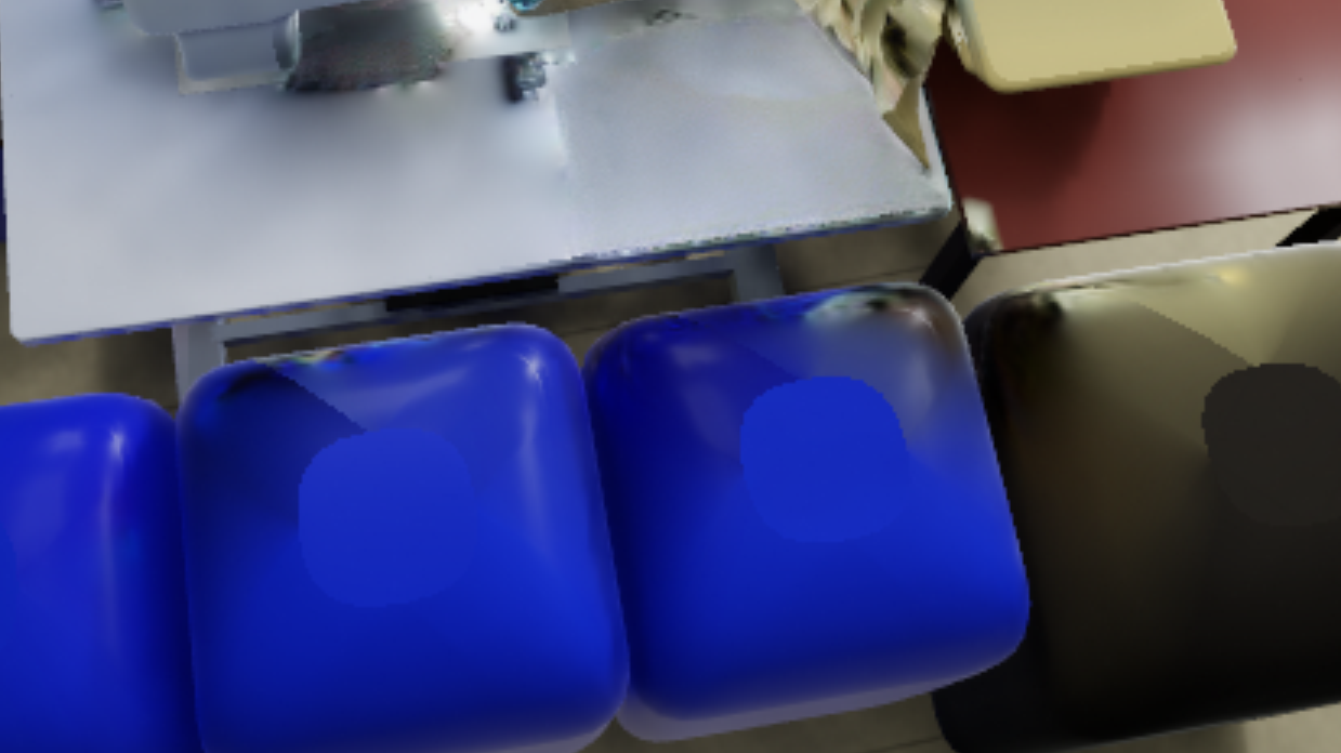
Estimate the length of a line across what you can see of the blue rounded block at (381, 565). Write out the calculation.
Actual size: about 49.0 cm
Edge pixels: (188, 593), (609, 534)
Apparent size = sqrt((609 - 188)^2 + (593 - 534)^2) = 425 px
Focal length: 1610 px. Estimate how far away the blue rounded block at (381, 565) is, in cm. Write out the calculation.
Depth = focal length * actual size / apparent size = 1610 * 49.0 / 425 = 185.6 cm
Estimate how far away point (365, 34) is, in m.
2.143
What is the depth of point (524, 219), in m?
2.066
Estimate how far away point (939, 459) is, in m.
1.942
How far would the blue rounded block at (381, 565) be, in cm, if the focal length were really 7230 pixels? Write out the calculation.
Depth = focal length * actual size / apparent size = 7230 * 49.0 / 425 = 833.6 cm
